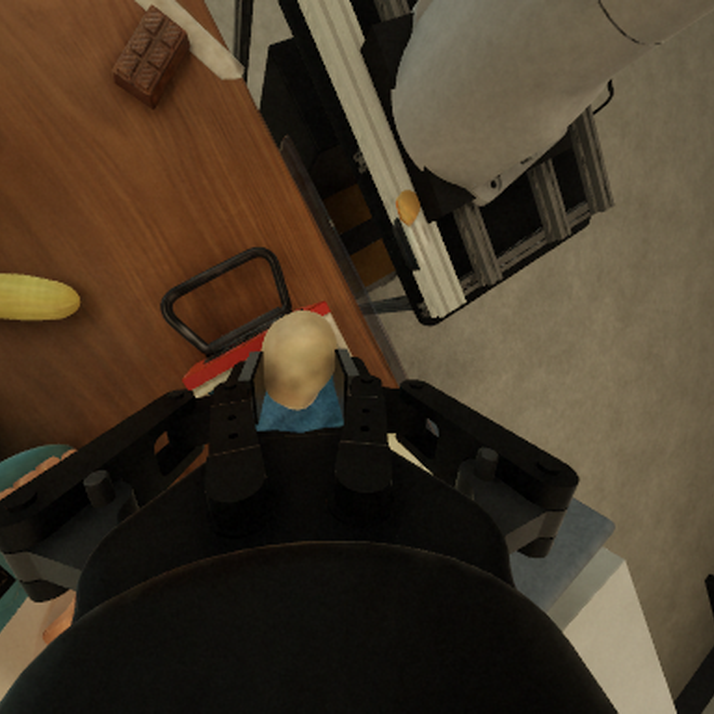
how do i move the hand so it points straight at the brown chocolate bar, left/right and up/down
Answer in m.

Left by 0.110m, then up by 0.203m.

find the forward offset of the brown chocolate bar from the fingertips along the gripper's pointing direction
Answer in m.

0.167m.

